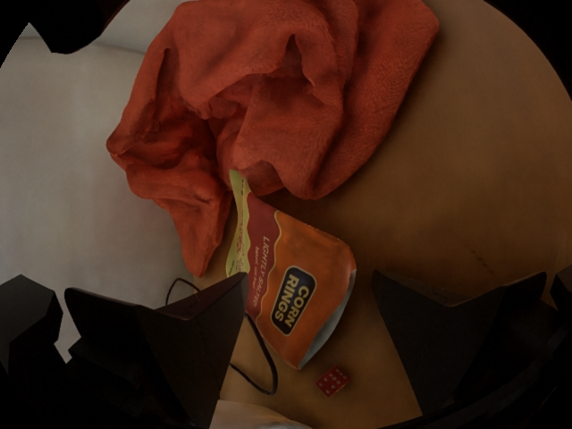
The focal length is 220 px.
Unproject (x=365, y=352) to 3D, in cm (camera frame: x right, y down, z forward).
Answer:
(4.9, 8.5, 11.2)

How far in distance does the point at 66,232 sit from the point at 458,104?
47.3 cm

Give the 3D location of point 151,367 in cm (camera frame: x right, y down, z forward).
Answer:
(-3.0, 3.4, 3.5)

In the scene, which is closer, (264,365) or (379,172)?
(379,172)

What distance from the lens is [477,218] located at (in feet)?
0.249

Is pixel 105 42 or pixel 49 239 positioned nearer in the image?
pixel 49 239

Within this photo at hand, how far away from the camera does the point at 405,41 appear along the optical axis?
0.085 m

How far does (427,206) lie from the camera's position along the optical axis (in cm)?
9.6

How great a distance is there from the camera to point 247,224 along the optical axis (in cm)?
14.9

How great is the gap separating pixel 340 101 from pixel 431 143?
0.057 meters

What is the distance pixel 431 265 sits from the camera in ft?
0.302

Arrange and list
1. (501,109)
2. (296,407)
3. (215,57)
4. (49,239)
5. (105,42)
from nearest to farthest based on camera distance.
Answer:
1. (501,109)
2. (215,57)
3. (296,407)
4. (49,239)
5. (105,42)

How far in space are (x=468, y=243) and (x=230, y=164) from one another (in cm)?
18.1

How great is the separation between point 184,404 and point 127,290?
361mm

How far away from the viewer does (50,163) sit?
205mm

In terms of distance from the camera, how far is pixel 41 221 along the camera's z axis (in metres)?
0.195

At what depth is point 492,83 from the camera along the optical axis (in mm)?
64
